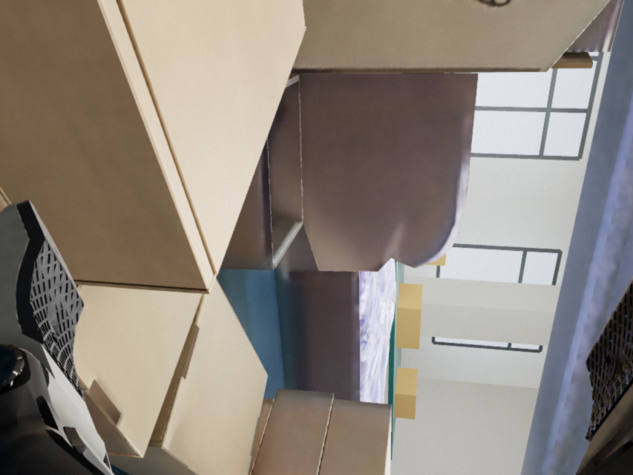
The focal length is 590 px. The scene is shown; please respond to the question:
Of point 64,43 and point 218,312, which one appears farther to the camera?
point 218,312

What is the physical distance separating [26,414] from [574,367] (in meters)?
1.51

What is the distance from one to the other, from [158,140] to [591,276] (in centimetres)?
132.6

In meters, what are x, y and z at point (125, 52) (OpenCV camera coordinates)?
(-0.045, -0.044, 0.141)

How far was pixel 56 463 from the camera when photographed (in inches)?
2.61

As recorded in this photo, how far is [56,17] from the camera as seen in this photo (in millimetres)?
135

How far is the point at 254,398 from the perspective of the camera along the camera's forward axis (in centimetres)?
48.9

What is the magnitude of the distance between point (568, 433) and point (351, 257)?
120.4 centimetres

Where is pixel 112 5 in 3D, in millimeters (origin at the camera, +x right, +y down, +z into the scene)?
(-46, -52, 135)

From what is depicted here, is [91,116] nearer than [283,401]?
Yes

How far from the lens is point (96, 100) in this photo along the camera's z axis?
0.15 meters

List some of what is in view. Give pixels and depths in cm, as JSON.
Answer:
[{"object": "stacked brown box", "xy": [288, 422], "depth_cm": 54.0}]

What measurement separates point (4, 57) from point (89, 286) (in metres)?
0.11

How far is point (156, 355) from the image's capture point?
0.992 feet

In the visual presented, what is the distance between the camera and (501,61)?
0.42m

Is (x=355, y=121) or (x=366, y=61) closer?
(x=366, y=61)

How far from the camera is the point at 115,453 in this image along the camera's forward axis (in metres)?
0.30

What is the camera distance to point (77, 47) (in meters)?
0.14
